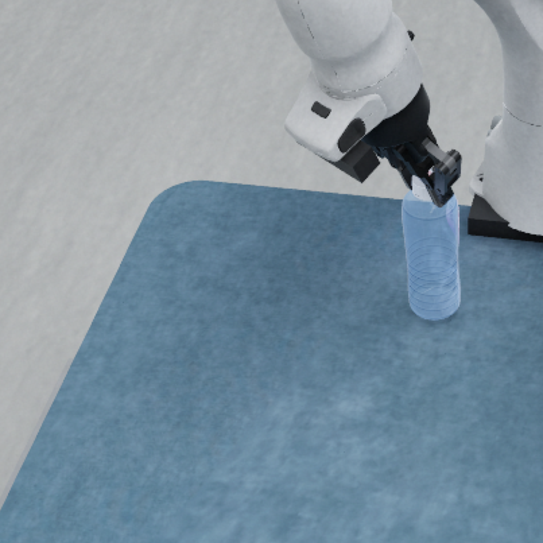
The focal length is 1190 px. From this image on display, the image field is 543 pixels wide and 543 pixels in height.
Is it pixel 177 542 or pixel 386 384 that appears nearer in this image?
pixel 177 542

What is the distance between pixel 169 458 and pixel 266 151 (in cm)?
166.2

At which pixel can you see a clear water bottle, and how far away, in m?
[437,259], 1.232 m

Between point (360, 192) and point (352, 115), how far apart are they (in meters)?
1.635

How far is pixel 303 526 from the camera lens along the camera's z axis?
113.1 cm

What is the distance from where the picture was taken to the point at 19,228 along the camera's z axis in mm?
2703

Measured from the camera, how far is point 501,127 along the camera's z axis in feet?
4.407

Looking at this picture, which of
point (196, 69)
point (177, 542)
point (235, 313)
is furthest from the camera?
point (196, 69)

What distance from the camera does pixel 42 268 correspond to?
2592mm

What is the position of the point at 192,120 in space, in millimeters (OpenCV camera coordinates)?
(-195, -369, 2929)

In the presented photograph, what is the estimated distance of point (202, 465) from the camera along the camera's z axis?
120.0 cm

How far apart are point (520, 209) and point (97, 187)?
1.585m

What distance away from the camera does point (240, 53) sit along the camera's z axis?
3124mm

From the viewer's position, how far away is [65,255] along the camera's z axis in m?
2.615

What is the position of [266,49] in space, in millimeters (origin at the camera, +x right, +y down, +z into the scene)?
(-14, -579, 3123)

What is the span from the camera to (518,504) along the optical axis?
3.673 feet

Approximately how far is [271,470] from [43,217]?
65.11 inches

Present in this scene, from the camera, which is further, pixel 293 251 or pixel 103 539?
pixel 293 251
